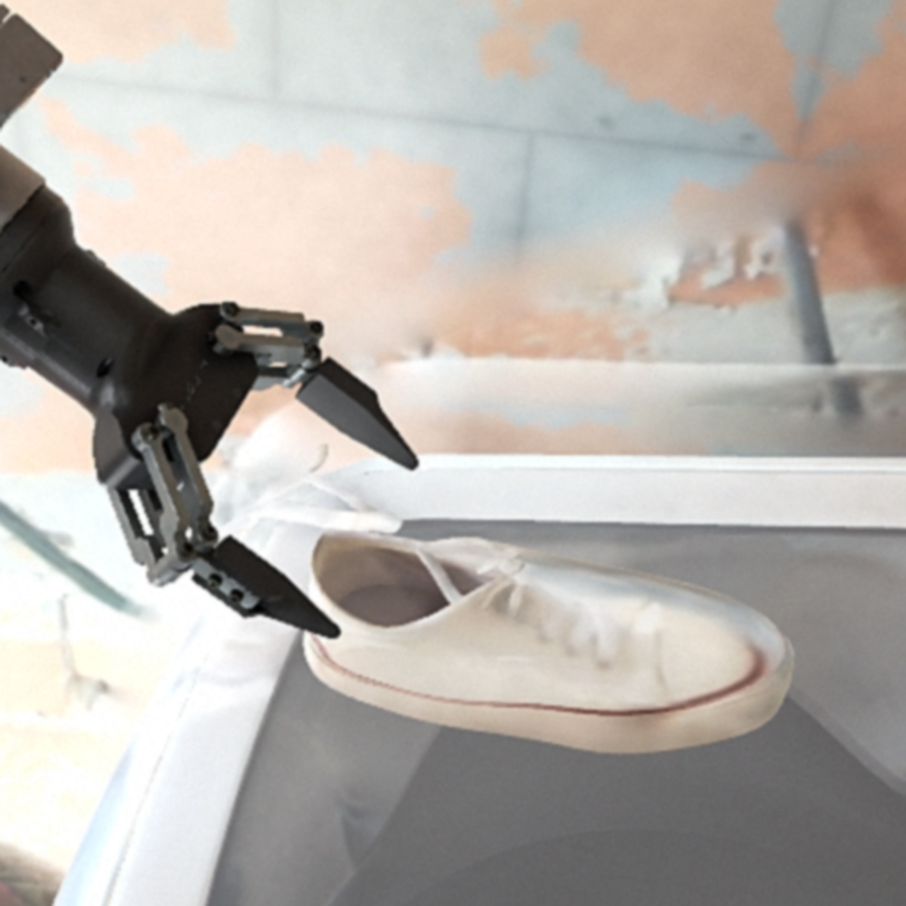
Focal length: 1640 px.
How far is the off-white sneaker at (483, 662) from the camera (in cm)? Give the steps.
Real size ~ 7.9 cm
Endpoints: (459, 726), (526, 548)
Size in the image = sqrt((526 - 459)**2 + (726 - 548)**2) = 190 px
Distance from the camera = focal length * real size / size in the image = 1640 * 7.9 / 190 = 68.2 cm
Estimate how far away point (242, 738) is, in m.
0.675
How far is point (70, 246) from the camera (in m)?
0.621
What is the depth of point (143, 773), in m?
0.694
